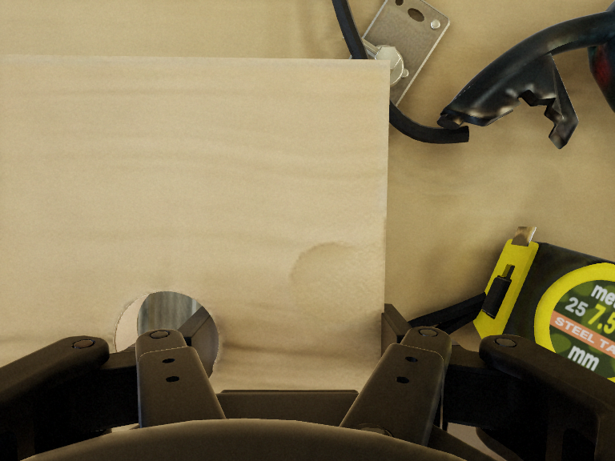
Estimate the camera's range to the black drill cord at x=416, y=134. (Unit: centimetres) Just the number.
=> 17.0
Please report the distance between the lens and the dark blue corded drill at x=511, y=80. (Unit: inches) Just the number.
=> 6.1
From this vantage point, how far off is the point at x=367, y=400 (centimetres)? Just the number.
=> 6.1
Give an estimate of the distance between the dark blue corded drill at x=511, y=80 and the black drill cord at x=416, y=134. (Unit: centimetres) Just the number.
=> 4.2
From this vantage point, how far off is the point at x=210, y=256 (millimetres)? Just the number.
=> 132
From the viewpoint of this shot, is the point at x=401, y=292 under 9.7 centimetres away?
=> No.
